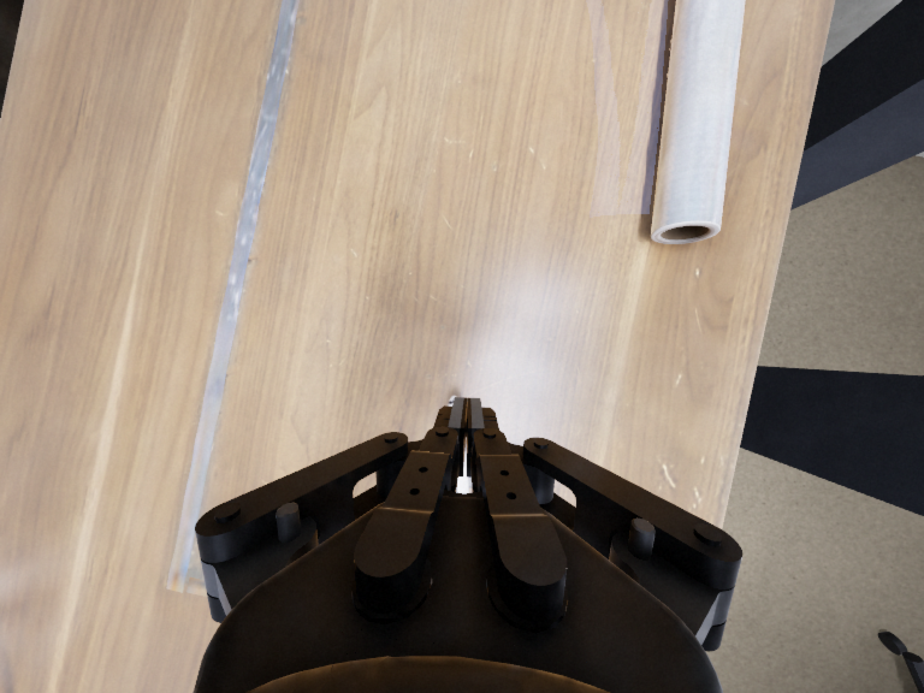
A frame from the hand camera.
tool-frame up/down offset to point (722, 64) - 222 mm up.
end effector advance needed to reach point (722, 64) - 113 mm.
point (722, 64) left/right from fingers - 179 mm to the right.
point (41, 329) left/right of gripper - Left.
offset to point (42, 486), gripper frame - 407 mm to the left, then 121 mm down, then 96 mm forward.
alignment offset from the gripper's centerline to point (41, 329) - 411 mm to the left, then 27 mm up.
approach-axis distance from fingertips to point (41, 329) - 127 mm.
